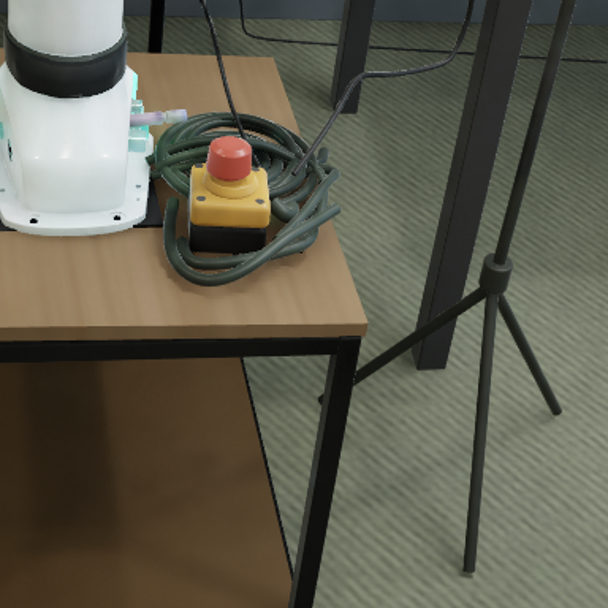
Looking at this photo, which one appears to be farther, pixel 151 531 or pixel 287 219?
pixel 151 531

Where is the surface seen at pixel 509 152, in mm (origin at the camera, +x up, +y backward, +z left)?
(274, -2712, -372)

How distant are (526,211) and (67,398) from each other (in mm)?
990

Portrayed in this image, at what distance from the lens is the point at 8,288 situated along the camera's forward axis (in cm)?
138.6

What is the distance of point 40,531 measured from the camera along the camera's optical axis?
5.714 ft

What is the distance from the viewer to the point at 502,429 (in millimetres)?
2168

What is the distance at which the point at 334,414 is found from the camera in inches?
58.22

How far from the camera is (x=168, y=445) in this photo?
187.2 centimetres

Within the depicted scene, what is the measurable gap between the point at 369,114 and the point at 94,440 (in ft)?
3.58

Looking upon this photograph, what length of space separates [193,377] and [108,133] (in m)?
0.58

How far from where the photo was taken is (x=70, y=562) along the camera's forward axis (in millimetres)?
1710

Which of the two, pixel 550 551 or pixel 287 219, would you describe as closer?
pixel 287 219

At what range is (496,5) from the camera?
1844mm

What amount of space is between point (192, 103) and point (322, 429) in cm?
41.6

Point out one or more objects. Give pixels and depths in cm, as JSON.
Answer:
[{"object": "emergency stop button", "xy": [233, 212], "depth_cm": 143.6}]

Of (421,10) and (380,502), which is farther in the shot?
(421,10)

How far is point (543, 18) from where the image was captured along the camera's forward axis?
3075 mm

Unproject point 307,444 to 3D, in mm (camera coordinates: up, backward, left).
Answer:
(-194, -2104, -6)
